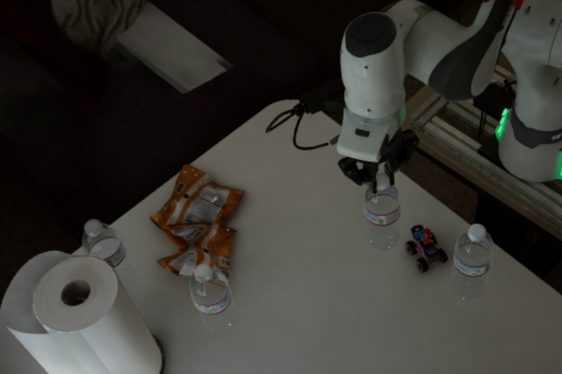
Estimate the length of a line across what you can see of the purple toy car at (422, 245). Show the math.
Physical span ≈ 7.4 cm
Opposite edges: (411, 228), (432, 262)
Span in pixels = sqrt((432 - 411)^2 + (262 - 228)^2) = 40 px
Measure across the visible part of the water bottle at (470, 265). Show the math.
Physical span ≈ 5.9 cm
Opposite edges: (453, 263), (489, 268)
Span in pixels = sqrt((489 - 453)^2 + (268 - 263)^2) = 36 px
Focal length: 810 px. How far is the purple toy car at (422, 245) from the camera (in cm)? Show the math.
Distance = focal length * physical span / span in pixels = 810 * 7.4 / 40 = 149.8 cm
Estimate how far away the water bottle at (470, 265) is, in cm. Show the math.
Distance = focal length * physical span / span in pixels = 810 * 5.9 / 36 = 132.8 cm
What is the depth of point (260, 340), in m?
1.415
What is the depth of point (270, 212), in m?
1.571
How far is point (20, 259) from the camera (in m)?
2.405
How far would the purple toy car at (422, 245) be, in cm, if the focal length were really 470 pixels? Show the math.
Distance = focal length * physical span / span in pixels = 470 * 7.4 / 40 = 87.0 cm
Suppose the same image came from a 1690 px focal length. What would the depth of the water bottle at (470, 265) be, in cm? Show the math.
Distance = focal length * physical span / span in pixels = 1690 * 5.9 / 36 = 277.0 cm
